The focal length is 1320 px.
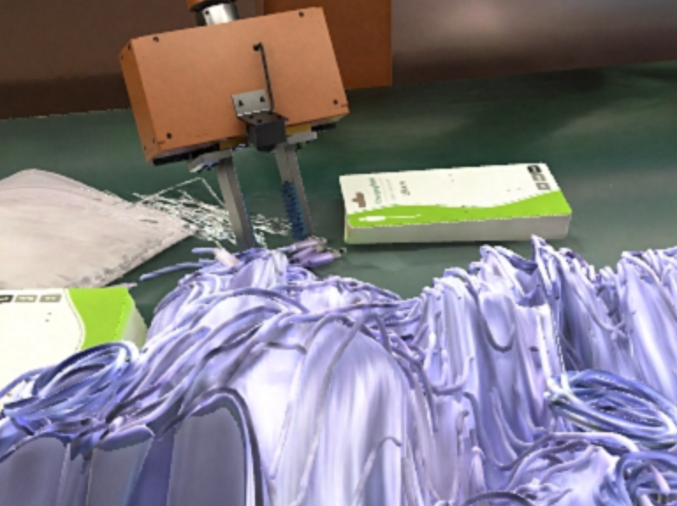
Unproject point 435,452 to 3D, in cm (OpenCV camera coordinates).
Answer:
(5.4, 11.2, 74.4)

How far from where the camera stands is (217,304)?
30.58 inches

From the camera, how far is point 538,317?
825 millimetres

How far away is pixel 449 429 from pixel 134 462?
0.644ft

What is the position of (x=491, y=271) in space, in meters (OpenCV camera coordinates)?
(0.105, 0.013, 0.912)

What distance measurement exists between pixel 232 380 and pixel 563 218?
46.6 centimetres

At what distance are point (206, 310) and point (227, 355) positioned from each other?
0.071 m

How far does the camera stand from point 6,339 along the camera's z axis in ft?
2.916

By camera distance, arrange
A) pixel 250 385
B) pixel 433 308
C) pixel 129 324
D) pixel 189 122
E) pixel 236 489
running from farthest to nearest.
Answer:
pixel 189 122
pixel 129 324
pixel 433 308
pixel 250 385
pixel 236 489

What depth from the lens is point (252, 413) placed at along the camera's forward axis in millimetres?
667

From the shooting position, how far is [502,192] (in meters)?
1.112

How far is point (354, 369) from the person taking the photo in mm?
700

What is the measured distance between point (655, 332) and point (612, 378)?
2.00 inches

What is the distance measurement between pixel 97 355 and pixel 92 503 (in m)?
0.150

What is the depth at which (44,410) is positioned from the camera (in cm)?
71.4

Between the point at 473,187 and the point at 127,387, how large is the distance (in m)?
0.473

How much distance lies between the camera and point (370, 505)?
650mm

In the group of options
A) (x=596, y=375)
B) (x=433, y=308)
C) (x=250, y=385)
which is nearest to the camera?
(x=250, y=385)

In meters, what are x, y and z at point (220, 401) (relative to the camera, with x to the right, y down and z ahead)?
(-0.059, 0.075, 0.662)

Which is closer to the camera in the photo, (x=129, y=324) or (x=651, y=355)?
(x=651, y=355)

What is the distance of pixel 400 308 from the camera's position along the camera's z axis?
88.2cm

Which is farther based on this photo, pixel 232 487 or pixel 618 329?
pixel 618 329
